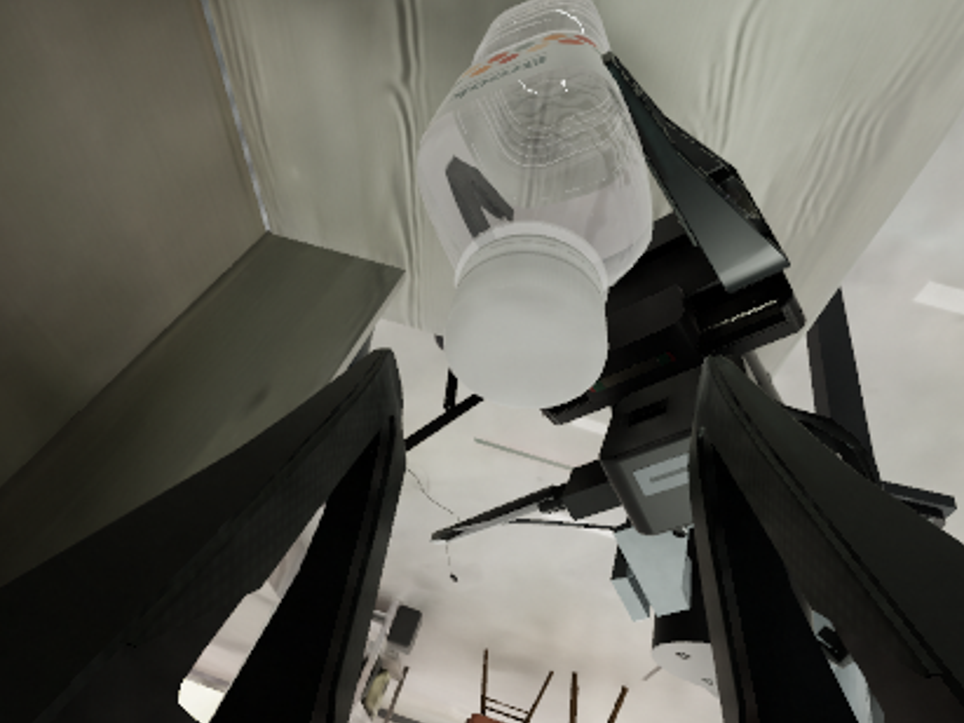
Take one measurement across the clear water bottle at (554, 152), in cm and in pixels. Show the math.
Real size ~ 5.8 cm
Opposite edges: (422, 194), (635, 127)
Size in pixels = sqrt((635 - 422)**2 + (194 - 127)**2) = 223 px
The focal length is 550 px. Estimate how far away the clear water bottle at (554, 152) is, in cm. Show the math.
Depth = focal length * real size / size in pixels = 550 * 5.8 / 223 = 14.3 cm
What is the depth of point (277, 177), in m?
0.446
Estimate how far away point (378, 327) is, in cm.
176.5
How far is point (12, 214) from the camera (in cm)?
28.4
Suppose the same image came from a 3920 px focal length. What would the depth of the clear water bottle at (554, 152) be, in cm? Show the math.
Depth = focal length * real size / size in pixels = 3920 * 5.8 / 223 = 102.0 cm
